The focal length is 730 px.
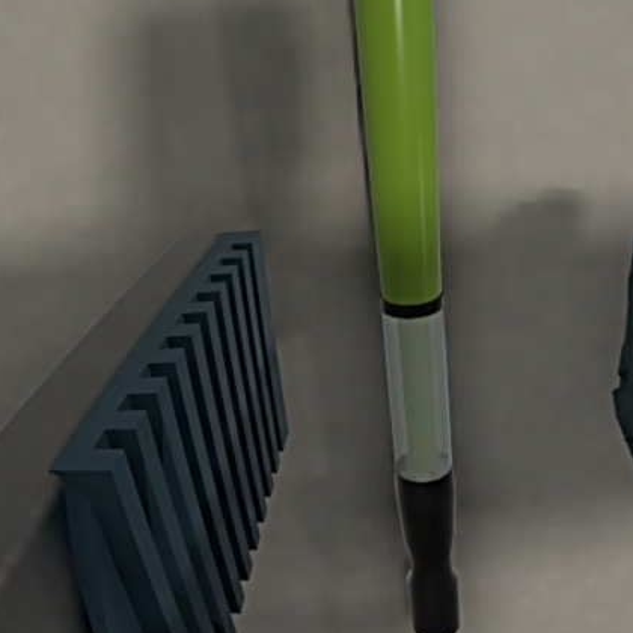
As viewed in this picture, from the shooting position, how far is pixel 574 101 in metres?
0.092

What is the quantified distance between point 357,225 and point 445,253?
13 mm

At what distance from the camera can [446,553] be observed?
11.8 cm

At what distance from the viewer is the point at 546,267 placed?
0.335 feet

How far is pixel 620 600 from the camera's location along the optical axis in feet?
0.421

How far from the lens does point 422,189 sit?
9.2 cm

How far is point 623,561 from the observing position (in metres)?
0.124

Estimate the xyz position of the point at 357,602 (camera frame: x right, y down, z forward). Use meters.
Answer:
(0.007, 0.056, 0.136)

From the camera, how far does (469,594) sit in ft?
0.431

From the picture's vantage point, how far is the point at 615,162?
0.094m

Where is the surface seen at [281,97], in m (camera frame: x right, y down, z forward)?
(-0.005, -0.030, 0.097)
